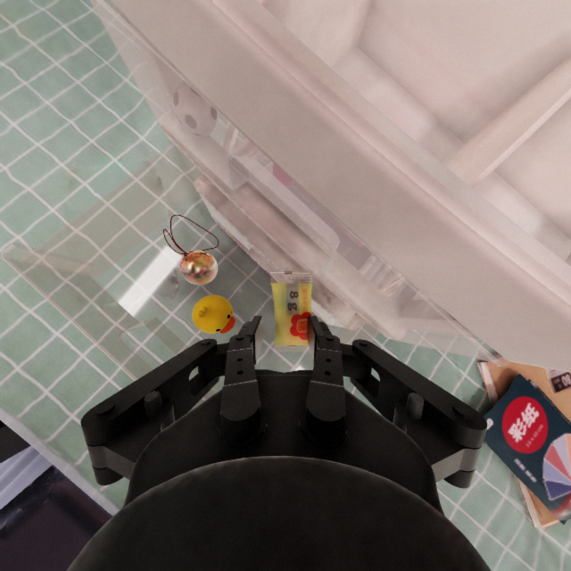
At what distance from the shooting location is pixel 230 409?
5.6 cm

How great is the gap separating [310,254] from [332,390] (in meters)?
0.081

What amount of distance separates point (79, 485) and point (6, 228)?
304mm

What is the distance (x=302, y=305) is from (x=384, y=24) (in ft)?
0.484

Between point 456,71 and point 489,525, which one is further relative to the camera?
point 489,525

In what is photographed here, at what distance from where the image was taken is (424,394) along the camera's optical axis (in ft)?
0.234

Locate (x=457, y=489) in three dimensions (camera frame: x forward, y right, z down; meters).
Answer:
(0.241, 0.221, 0.262)

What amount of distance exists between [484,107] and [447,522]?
11.1 cm

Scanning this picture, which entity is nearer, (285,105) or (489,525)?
(285,105)

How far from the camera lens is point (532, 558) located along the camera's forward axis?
0.238m

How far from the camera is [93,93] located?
0.839 feet

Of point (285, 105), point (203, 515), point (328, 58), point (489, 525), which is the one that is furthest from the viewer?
point (489, 525)

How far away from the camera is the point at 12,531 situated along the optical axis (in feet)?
0.846

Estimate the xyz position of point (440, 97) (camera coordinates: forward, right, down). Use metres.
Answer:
(0.069, 0.057, -0.070)

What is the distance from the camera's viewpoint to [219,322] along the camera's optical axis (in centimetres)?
14.2

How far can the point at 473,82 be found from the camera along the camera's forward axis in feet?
0.202

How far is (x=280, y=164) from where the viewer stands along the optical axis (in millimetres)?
63
